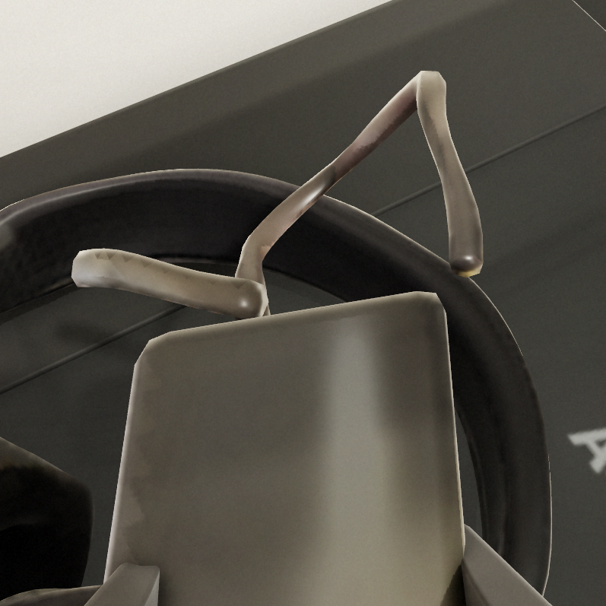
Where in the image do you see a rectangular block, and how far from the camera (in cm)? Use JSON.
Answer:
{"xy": [264, 564], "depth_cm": 9.1}

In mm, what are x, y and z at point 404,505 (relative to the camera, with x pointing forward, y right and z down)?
(94, 11, 23)

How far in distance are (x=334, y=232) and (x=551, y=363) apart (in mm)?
84

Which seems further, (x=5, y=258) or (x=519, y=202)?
(x=519, y=202)

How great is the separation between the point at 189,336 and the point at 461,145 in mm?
223

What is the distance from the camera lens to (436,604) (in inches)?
3.46

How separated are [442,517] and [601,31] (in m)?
0.30

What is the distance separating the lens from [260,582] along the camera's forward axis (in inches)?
3.53

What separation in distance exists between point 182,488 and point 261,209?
152mm

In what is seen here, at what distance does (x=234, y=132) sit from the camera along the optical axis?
314 millimetres

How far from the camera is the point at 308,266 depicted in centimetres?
25.1

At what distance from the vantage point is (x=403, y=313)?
0.11 meters

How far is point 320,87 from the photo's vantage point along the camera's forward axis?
0.33 meters

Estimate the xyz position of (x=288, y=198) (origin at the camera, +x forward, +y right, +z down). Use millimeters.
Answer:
(171, -3, -21)

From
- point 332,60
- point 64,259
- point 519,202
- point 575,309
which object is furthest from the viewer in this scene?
point 332,60

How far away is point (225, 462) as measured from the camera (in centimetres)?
9.7

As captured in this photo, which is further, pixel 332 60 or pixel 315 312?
pixel 332 60

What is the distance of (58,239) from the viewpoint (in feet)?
0.80
